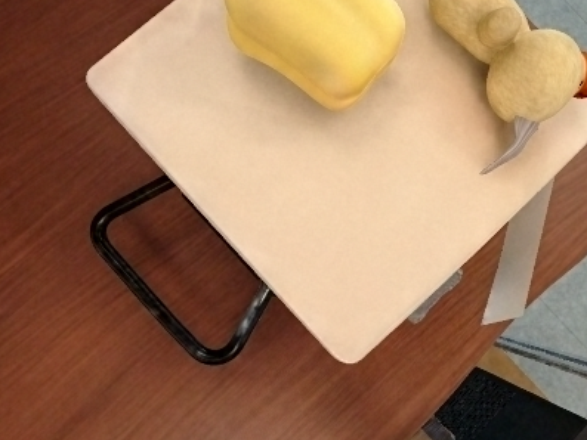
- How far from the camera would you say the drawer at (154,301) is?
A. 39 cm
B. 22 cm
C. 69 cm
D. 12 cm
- B.
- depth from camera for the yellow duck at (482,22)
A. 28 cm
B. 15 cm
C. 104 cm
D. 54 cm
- B.
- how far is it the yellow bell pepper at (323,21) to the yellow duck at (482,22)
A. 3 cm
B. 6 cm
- B.
